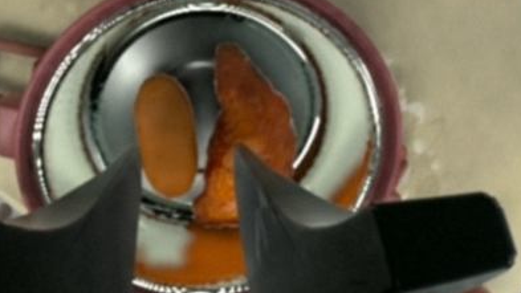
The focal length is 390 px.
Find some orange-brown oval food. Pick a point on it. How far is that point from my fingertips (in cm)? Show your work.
Where the fingertips would meet: at (183, 137), depth ≈ 14.7 cm
Orange-brown oval food: at (161, 155), depth ≈ 17.7 cm
Ahead = object depth − fingertip depth = 17.7 − 14.7 = 3.0 cm
Right of the fingertips ≈ -1.2 cm
Down from the fingertips ≈ 0.9 cm
Total distance = √(ahead² + right² + down²) = √(3.0² + (-1.2)² + 0.9²) = 3.4 cm
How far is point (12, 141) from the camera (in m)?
0.124
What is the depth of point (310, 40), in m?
0.163
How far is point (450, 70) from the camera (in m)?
0.191
